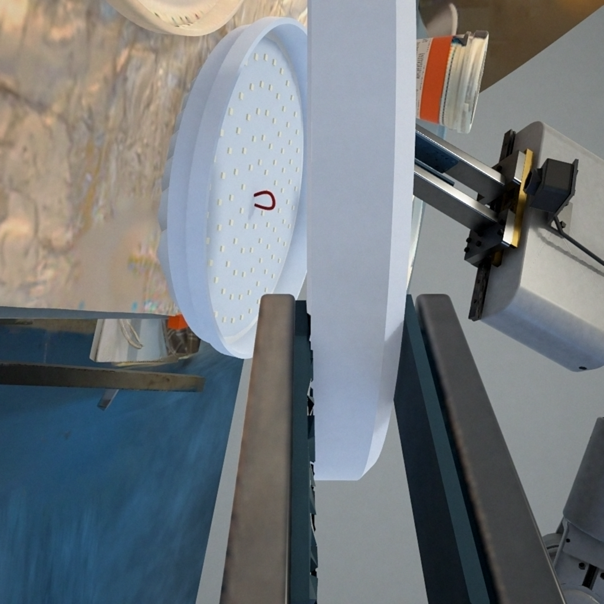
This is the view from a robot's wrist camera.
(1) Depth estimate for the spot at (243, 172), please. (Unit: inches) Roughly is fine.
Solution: approximately 11 inches
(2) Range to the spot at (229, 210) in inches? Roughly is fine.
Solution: approximately 11 inches
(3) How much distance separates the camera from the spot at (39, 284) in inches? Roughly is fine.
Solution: approximately 7 inches
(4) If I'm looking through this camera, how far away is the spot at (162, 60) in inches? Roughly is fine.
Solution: approximately 9 inches
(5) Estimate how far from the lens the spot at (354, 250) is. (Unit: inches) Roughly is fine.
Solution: approximately 3 inches
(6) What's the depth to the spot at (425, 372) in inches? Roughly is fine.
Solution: approximately 3 inches
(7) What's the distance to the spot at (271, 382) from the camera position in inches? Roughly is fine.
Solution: approximately 3 inches
